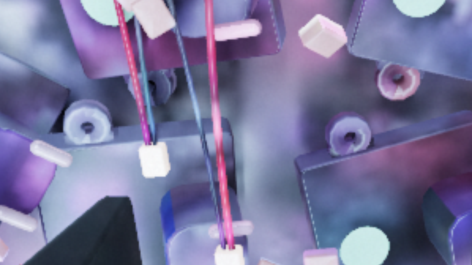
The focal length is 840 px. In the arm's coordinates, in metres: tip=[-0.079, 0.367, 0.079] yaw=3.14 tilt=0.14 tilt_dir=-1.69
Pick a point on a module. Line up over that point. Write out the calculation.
Module: at (400, 213)
Where the gripper would land: (299, 3)
Offset right in the image ≈ 0.019 m
Offset up in the image ≈ -0.038 m
Image right, in the arm's axes = (cos(yaw), sin(yaw)) = (cos(3.14), sin(3.14)) = (-1.000, 0.002)
Image up, in the arm's axes = (-sin(yaw), cos(yaw)) = (-0.002, -1.000)
Move = offset right × image right + offset up × image up = 0.019 × (-1.000, 0.002) + (-0.038) × (-0.002, -1.000) = (-0.019, 0.038) m
Goal = tip + move = (-0.079, 0.367) + (-0.019, 0.038) = (-0.098, 0.405) m
Length of the move = √((-0.019)² + 0.038²) = 0.042 m
Lined up to begin with (within 0.02 m)? 0.042 ≥ 0.02, so no
